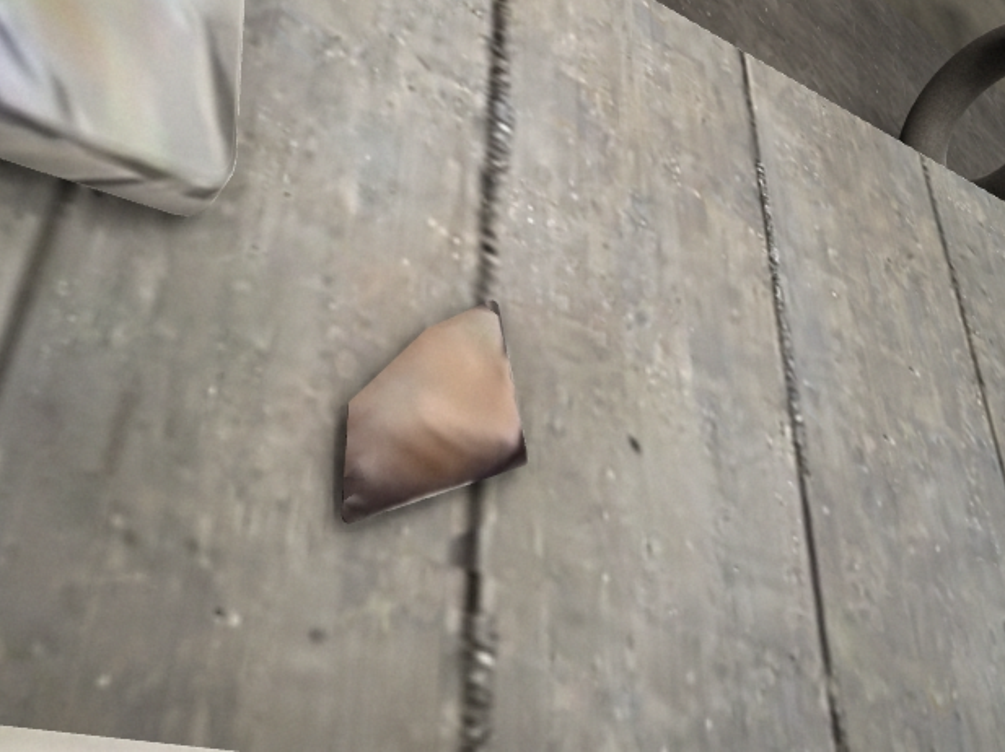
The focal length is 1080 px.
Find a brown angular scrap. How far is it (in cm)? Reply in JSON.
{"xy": [463, 380], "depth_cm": 32.9}
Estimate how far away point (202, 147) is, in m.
0.30
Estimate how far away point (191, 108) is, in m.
0.30
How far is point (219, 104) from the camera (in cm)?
31.1
